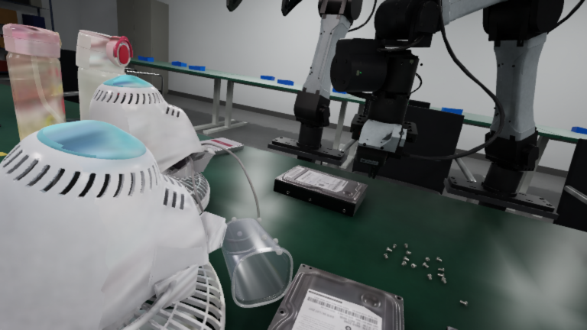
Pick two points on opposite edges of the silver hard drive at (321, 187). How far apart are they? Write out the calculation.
Physical span ≈ 14.7 cm
Opposite edges: (281, 174), (361, 201)
Apparent span = √((361 - 281)² + (201 - 174)²) = 84 px
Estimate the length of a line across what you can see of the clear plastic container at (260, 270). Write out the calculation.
Physical span ≈ 9.1 cm
Opposite edges: (249, 217), (268, 303)
Apparent span = √((268 - 249)² + (303 - 217)²) = 88 px
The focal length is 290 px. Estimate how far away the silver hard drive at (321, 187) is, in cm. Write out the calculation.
Distance from the camera = focal length · physical span / apparent span = 290 · 14.7 / 84 = 50.8 cm
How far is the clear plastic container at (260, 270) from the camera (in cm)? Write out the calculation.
Distance from the camera = focal length · physical span / apparent span = 290 · 9.1 / 88 = 30.0 cm
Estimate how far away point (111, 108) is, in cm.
32.7
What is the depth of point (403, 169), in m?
1.534
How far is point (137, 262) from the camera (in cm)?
17.4
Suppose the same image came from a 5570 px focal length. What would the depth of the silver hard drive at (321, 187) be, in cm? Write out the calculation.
Distance from the camera = focal length · physical span / apparent span = 5570 · 14.7 / 84 = 974.8 cm
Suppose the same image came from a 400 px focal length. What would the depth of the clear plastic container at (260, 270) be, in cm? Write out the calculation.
Distance from the camera = focal length · physical span / apparent span = 400 · 9.1 / 88 = 41.4 cm
